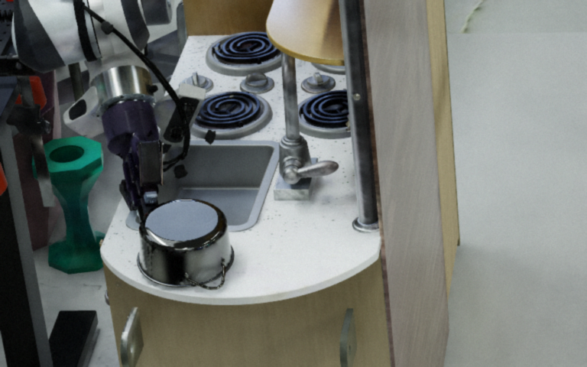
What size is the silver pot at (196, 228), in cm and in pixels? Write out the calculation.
Real size ≈ 12.6 cm
Edge pixels: (139, 240), (232, 246)
Apparent size = √((232 − 139)² + (246 − 240)²) = 93 px
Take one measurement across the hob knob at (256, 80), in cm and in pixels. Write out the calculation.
Real size ≈ 3.5 cm
Edge pixels: (245, 80), (268, 80)
Apparent size = 268 − 245 = 23 px
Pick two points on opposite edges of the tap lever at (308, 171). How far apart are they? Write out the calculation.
Real size ≈ 7.2 cm
Edge pixels: (282, 171), (334, 171)
Apparent size = 334 − 282 = 52 px
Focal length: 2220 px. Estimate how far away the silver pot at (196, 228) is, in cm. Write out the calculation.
Distance = focal length × real size / apparent size = 2220 × 12.6 / 93 = 300.8 cm
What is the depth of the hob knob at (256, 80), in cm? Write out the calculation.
Distance = focal length × real size / apparent size = 2220 × 3.5 / 23 = 337.8 cm
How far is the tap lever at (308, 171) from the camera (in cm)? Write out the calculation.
Distance = focal length × real size / apparent size = 2220 × 7.2 / 52 = 307.4 cm
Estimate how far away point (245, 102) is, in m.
3.335
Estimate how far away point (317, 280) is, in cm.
291.0
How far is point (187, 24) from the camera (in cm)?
357.6
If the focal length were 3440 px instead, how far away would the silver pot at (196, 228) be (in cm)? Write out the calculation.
Distance = focal length × real size / apparent size = 3440 × 12.6 / 93 = 466.1 cm
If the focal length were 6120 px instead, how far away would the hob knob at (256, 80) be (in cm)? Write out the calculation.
Distance = focal length × real size / apparent size = 6120 × 3.5 / 23 = 931.3 cm
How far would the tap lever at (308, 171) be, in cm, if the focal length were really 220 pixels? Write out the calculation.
Distance = focal length × real size / apparent size = 220 × 7.2 / 52 = 30.5 cm
